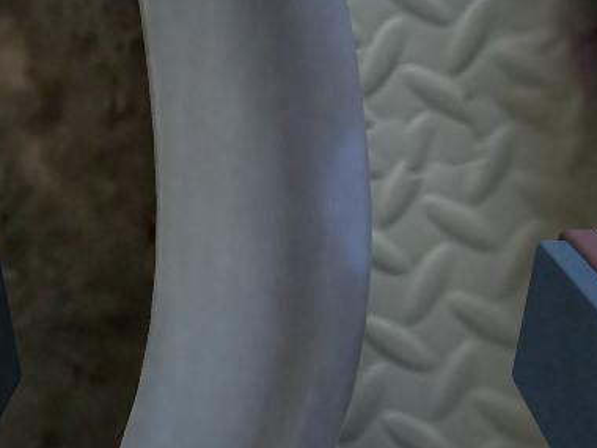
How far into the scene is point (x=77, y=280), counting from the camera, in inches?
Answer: 8.0 in
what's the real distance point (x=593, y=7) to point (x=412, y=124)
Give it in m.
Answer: 0.072 m
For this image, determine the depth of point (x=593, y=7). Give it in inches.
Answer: 8.9 in
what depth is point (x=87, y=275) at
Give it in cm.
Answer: 20.3 cm
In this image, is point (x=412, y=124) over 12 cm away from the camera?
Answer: yes
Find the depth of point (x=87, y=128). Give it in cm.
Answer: 20.5 cm
